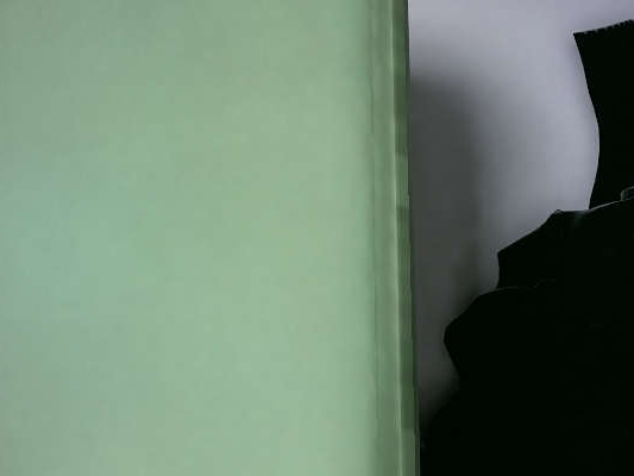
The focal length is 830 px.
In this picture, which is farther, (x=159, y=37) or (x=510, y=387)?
(x=510, y=387)

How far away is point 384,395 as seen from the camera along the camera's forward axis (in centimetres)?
15.1

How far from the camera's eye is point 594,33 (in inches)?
12.94

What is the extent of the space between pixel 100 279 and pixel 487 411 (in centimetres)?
15.5

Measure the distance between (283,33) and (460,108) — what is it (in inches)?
5.88

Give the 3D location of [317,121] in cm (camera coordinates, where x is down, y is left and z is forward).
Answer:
(-2.6, 0.0, 18.7)

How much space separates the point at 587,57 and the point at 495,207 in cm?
7.1

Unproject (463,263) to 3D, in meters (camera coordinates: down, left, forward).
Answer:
(0.010, -0.057, 0.319)

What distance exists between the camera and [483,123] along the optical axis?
0.33 metres

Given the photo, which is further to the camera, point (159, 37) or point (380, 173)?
point (159, 37)

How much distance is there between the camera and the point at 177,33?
21.8 centimetres

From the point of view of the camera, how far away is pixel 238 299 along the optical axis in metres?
0.19

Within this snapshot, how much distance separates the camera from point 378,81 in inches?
6.37

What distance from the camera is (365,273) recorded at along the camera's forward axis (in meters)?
0.17

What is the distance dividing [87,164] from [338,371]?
4.01 inches

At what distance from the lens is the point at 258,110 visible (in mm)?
197

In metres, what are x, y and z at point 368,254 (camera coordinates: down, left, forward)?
(0.003, -0.011, 0.173)

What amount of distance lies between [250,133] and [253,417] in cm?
6.6

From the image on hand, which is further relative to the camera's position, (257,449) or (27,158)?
(27,158)

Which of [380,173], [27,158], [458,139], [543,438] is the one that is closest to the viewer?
[380,173]

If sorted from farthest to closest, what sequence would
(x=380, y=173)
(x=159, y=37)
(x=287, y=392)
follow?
1. (x=159, y=37)
2. (x=287, y=392)
3. (x=380, y=173)

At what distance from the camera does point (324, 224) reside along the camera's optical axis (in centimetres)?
18.2

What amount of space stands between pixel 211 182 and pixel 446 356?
0.476 ft
